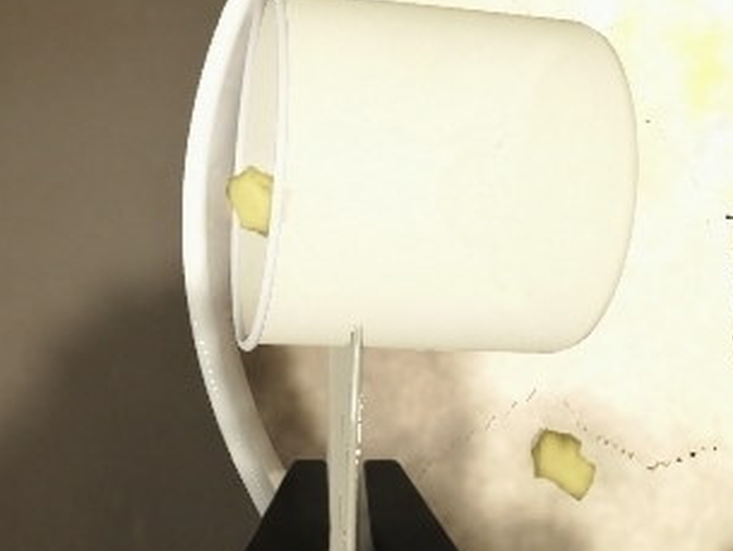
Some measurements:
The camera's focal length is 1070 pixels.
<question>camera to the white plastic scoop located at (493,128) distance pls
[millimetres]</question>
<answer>122 mm</answer>
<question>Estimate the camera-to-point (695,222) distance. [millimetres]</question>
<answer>169 mm</answer>
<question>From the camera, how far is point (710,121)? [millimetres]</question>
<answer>169 mm</answer>
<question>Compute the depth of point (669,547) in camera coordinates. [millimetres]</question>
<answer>163 mm</answer>
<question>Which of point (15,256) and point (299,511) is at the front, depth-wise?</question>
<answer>point (299,511)</answer>
